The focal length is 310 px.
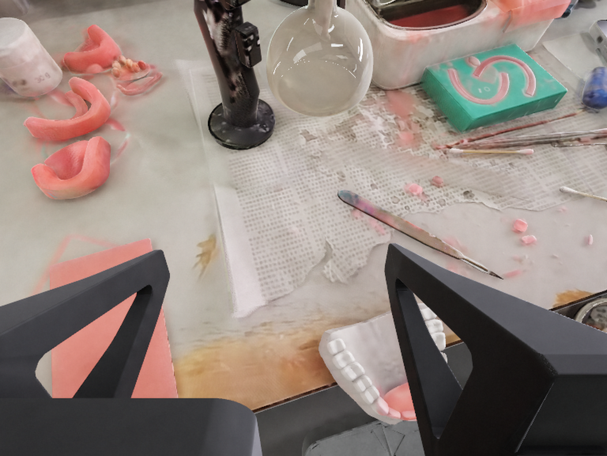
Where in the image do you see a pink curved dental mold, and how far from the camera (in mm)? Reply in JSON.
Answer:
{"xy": [64, 175], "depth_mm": 258}

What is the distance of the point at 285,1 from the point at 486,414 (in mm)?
443

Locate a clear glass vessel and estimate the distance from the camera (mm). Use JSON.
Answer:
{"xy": [319, 35], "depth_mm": 246}

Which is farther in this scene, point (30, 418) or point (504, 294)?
point (504, 294)

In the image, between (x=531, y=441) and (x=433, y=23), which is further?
(x=433, y=23)

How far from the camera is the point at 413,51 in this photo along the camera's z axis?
10.95 inches

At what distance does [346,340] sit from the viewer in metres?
0.187

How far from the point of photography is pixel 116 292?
0.094 m

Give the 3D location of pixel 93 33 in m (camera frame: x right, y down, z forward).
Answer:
(-0.221, -0.205, 0.327)

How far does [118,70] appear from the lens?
31.3 centimetres

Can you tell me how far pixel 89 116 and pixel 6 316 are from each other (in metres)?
0.273

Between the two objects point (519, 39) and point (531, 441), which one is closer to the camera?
point (531, 441)

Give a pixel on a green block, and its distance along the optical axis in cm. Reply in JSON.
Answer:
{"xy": [487, 77], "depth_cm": 29.3}

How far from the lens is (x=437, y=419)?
0.291ft

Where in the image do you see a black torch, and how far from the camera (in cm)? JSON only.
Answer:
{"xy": [232, 59], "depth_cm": 21.7}

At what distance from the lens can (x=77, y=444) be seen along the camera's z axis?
0.042 meters

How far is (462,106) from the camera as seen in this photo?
0.906 ft

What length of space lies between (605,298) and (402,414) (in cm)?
90.2

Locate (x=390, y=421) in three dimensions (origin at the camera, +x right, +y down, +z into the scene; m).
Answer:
(0.051, 0.113, 0.181)

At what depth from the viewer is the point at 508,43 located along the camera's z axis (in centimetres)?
31.3

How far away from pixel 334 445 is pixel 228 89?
71.5cm
